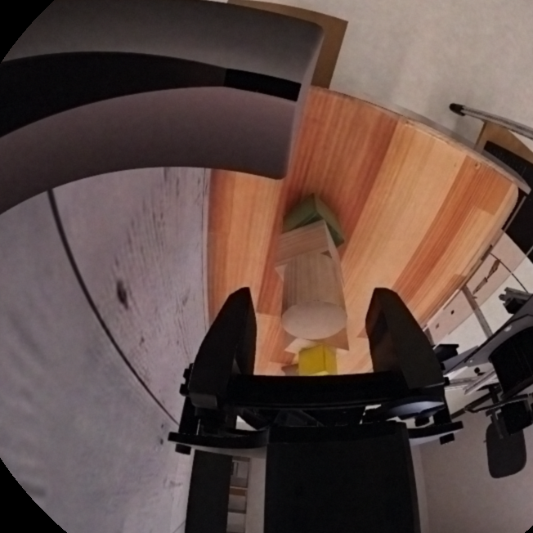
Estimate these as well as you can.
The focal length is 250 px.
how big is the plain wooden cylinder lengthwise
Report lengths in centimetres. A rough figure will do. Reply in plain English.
Approximately 4 centimeters.

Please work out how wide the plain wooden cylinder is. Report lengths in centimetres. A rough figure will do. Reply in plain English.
Best guess: 3 centimeters.

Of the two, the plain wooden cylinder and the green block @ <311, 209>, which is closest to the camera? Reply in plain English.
The plain wooden cylinder is nearer the lens.

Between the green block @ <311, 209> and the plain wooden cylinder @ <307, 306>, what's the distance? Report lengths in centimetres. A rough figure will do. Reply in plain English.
Somewhere around 7 centimeters.

